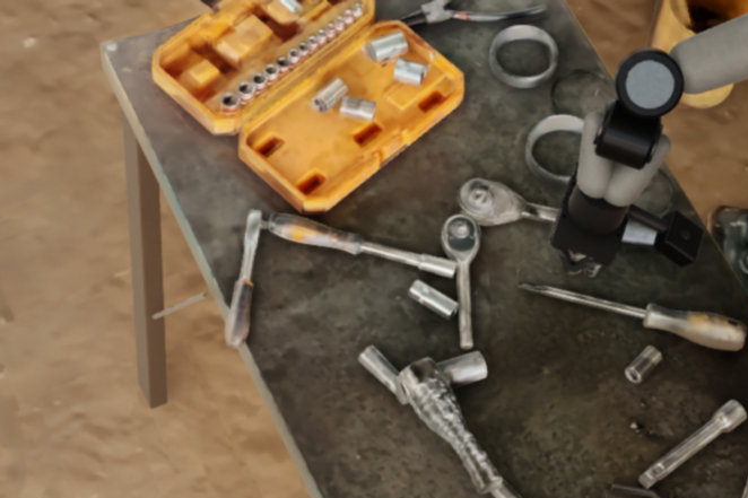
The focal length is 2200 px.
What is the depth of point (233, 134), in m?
2.361
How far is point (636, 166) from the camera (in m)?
2.117
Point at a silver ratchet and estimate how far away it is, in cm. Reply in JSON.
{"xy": [490, 195], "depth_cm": 232.0}
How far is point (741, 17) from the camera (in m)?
2.066
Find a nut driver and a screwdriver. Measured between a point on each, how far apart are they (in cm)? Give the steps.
Nut driver: pixel (357, 243), depth ≈ 228.1 cm
Screwdriver: pixel (712, 329), depth ≈ 223.3 cm
Offset in the image plane ≈ 37.0 cm
Depth offset = 228.1 - 223.3 = 4.8 cm
Distance = sqrt(offset in the image plane^2 + depth offset^2) = sqrt(37.0^2 + 4.8^2) = 37.3 cm
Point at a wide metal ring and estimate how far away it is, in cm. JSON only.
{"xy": [576, 122], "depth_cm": 237.3}
